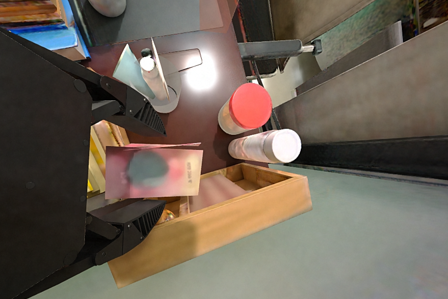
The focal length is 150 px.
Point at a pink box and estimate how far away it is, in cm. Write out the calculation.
Position in the image: (171, 176)
Edges: (153, 144), (154, 197)
Span in the image = √((154 − 153)² + (197 − 144)²) = 53 px
Actual span ≈ 6.0 cm
Distance from the camera = focal length × actual span / span in the image = 150 × 6.0 / 53 = 17.0 cm
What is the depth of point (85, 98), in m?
0.066
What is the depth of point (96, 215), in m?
0.304
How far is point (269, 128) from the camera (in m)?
0.506
